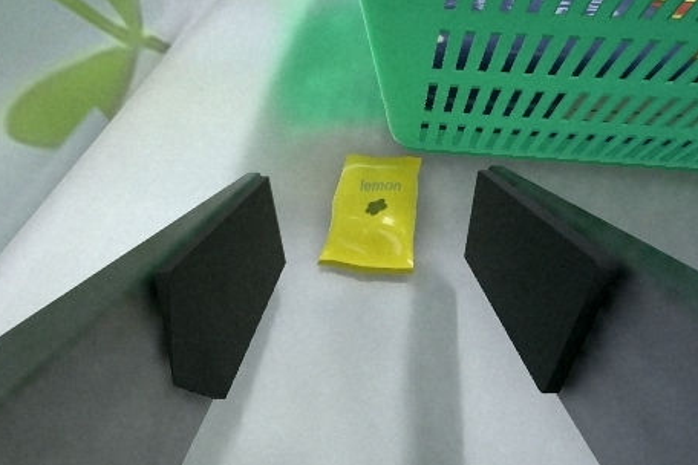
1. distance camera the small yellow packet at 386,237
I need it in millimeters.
Around 113 mm.
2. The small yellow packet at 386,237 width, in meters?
Around 0.033 m.
